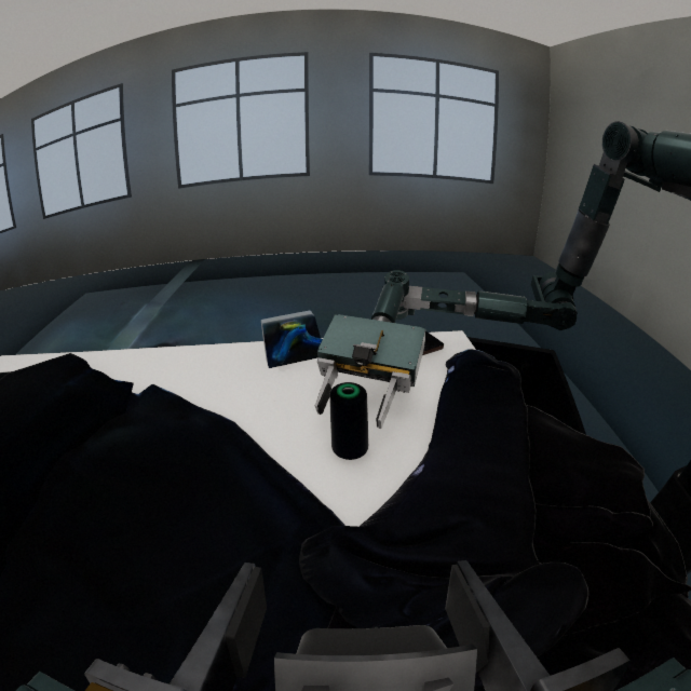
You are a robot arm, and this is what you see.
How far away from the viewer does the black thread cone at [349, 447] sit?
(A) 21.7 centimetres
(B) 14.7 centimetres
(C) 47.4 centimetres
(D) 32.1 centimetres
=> C
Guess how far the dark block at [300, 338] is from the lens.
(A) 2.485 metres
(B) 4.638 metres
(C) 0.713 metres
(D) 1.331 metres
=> C
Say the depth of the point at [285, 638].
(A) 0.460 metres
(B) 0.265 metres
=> B
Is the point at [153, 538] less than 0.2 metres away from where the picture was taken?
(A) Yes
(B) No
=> B
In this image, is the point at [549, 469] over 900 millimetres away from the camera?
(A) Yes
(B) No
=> B
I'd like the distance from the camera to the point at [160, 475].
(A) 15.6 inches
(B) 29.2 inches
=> A
